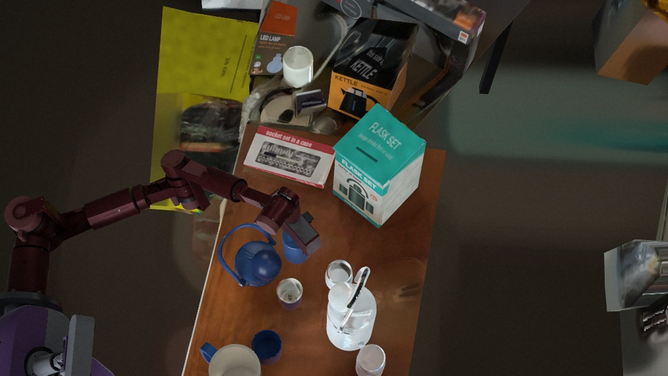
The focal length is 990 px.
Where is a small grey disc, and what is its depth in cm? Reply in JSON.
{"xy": [329, 123], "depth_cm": 293.0}
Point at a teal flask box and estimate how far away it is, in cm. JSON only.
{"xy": [380, 183], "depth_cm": 253.8}
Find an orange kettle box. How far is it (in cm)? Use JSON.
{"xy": [379, 63], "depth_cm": 280.5}
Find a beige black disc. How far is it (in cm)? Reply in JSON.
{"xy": [280, 103], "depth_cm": 295.2}
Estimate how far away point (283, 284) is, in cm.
263.9
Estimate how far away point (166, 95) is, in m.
3.257
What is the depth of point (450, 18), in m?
2.810
